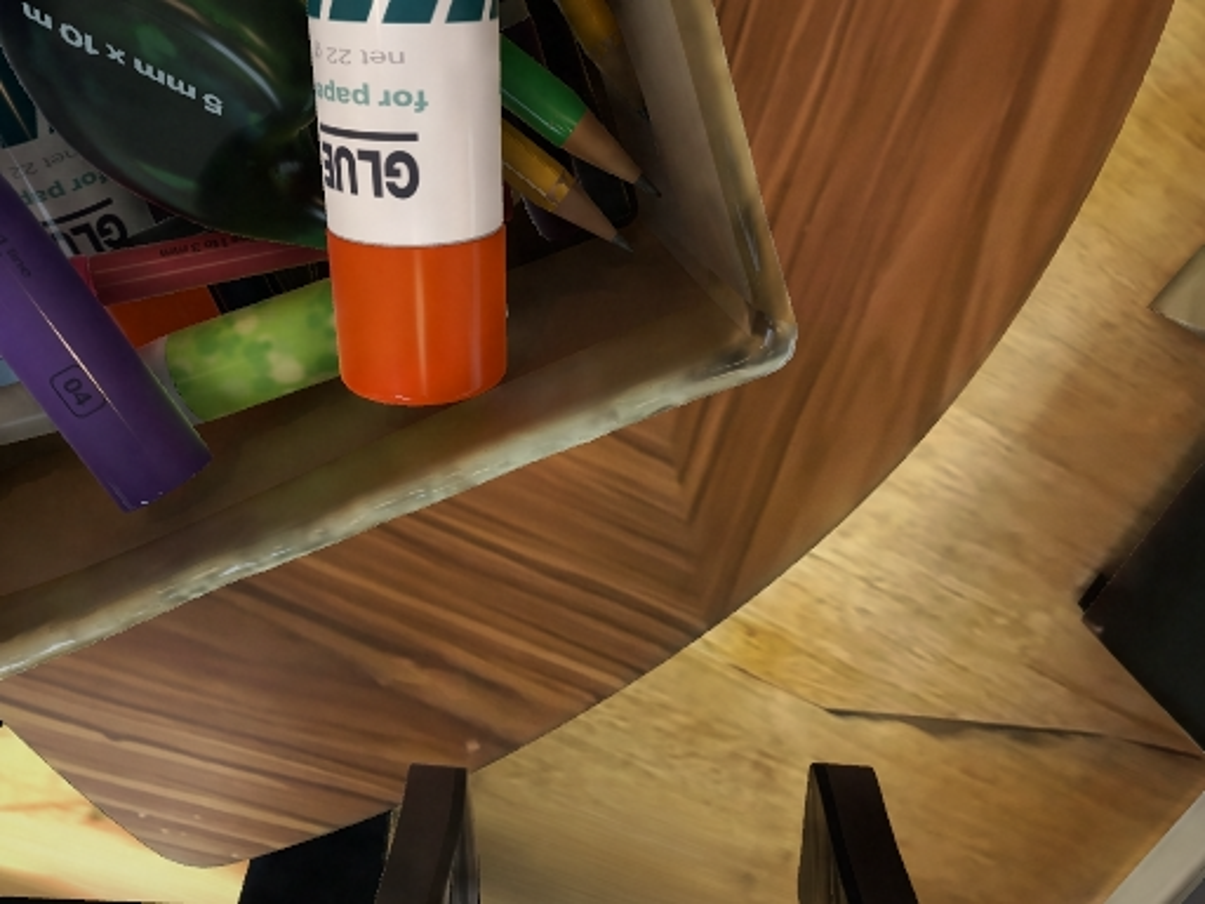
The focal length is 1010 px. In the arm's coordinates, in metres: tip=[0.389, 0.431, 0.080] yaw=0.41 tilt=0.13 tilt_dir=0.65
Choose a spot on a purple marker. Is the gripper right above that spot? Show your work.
Purple marker: at (62, 328)
Going straight down, the gripper lands at: (551, 414)
Offset right in the image ≈ -0.085 m
Offset up in the image ≈ 0.045 m
Image right, in the arm's axes = (cos(yaw), sin(yaw)) = (cos(0.41), sin(0.41)) = (0.917, 0.399)
Image up, in the arm's axes = (-sin(yaw), cos(yaw)) = (-0.399, 0.917)
Move = offset right × image right + offset up × image up = -0.085 × (0.917, 0.399) + 0.045 × (-0.399, 0.917) = (-0.096, 0.007) m
Target = tip + move = (0.389, 0.431) + (-0.096, 0.007) = (0.293, 0.438) m
Distance to move = √((-0.096)² + 0.007²) = 0.096 m
Lined up (within 0.02 m)? 0.096 ≥ 0.02, so no
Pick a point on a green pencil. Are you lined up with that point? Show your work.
Green pencil: at (551, 116)
Going straight down, the gripper lands at: (551, 414)
Offset right in the image ≈ -0.005 m
Offset up in the image ≈ 0.077 m
Image right, in the arm's axes = (cos(yaw), sin(yaw)) = (cos(0.41), sin(0.41)) = (0.917, 0.399)
Image up, in the arm's axes = (-sin(yaw), cos(yaw)) = (-0.399, 0.917)
Move = offset right × image right + offset up × image up = -0.005 × (0.917, 0.399) + 0.077 × (-0.399, 0.917) = (-0.035, 0.069) m
Target = tip + move = (0.389, 0.431) + (-0.035, 0.069) = (0.354, 0.500) m
Distance to move = √((-0.035)² + 0.069²) = 0.077 m
Lined up (within 0.02 m)? 0.077 ≥ 0.02, so no
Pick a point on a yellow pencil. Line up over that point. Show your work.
Yellow pencil: at (535, 177)
Going straight down, the gripper lands at: (551, 414)
Offset right in the image ≈ -0.008 m
Offset up in the image ≈ 0.068 m
Image right, in the arm's axes = (cos(yaw), sin(yaw)) = (cos(0.41), sin(0.41)) = (0.917, 0.399)
Image up, in the arm's axes = (-sin(yaw), cos(yaw)) = (-0.399, 0.917)
Move = offset right × image right + offset up × image up = -0.008 × (0.917, 0.399) + 0.068 × (-0.399, 0.917) = (-0.034, 0.059) m
Target = tip + move = (0.389, 0.431) + (-0.034, 0.059) = (0.355, 0.490) m
Distance to move = √((-0.034)² + 0.059²) = 0.068 m
Lined up before moving (within 0.02 m)? 0.068 ≥ 0.02, so no
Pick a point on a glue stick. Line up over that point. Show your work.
Glue stick: at (398, 62)
Going straight down, the gripper lands at: (551, 414)
Offset right in the image ≈ -0.027 m
Offset up in the image ≈ 0.086 m
Image right, in the arm's axes = (cos(yaw), sin(yaw)) = (cos(0.41), sin(0.41)) = (0.917, 0.399)
Image up, in the arm's axes = (-sin(yaw), cos(yaw)) = (-0.399, 0.917)
Move = offset right × image right + offset up × image up = -0.027 × (0.917, 0.399) + 0.086 × (-0.399, 0.917) = (-0.059, 0.068) m
Target = tip + move = (0.389, 0.431) + (-0.059, 0.068) = (0.330, 0.499) m
Distance to move = √((-0.059)² + 0.068²) = 0.090 m
Lined up before moving (within 0.02 m)? 0.090 ≥ 0.02, so no
